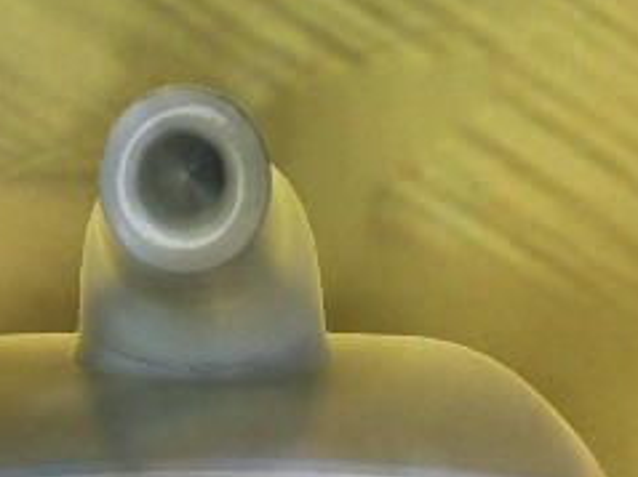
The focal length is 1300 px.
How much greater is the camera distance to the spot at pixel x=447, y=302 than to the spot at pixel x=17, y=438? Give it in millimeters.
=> 102
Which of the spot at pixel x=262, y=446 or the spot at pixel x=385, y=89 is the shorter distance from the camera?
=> spot at pixel x=262, y=446
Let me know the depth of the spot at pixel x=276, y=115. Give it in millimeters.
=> 179
